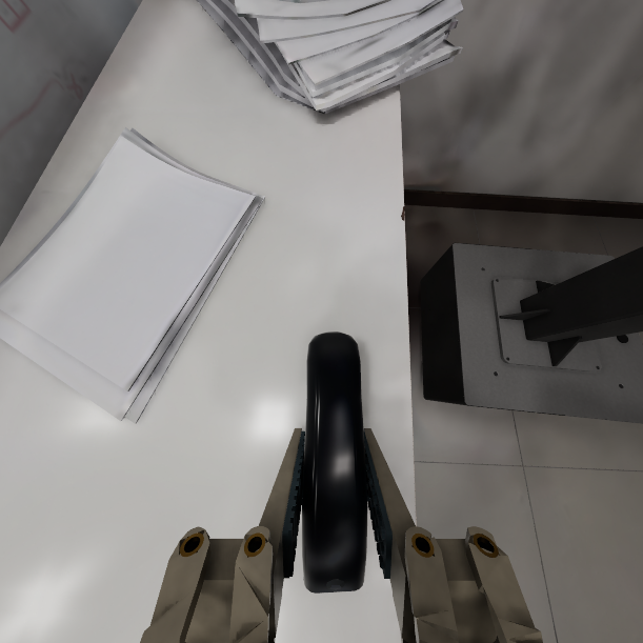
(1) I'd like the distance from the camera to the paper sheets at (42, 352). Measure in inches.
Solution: ~7.1 in
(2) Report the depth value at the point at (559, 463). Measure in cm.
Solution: ~72.7 cm
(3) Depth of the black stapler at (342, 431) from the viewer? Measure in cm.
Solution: ~9.5 cm
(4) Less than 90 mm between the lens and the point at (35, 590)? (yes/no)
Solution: No
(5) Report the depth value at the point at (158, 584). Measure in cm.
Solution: ~13.5 cm
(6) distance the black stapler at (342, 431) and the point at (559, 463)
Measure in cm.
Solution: ~116.4 cm
